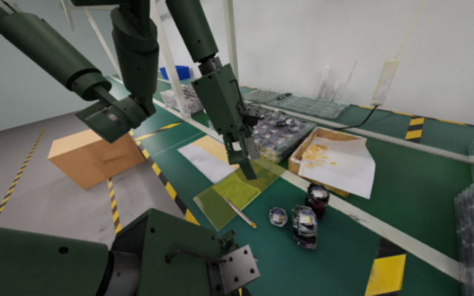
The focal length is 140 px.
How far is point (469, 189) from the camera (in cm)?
35.1
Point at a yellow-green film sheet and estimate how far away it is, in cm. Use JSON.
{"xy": [207, 200], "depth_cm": 43.5}
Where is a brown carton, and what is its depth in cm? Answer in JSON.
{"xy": [81, 166], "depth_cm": 144.7}
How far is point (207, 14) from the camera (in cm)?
141.2
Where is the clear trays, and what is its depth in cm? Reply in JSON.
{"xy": [314, 105], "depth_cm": 90.7}
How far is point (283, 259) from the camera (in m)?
0.307
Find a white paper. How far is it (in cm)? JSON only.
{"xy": [348, 177], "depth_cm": 39.2}
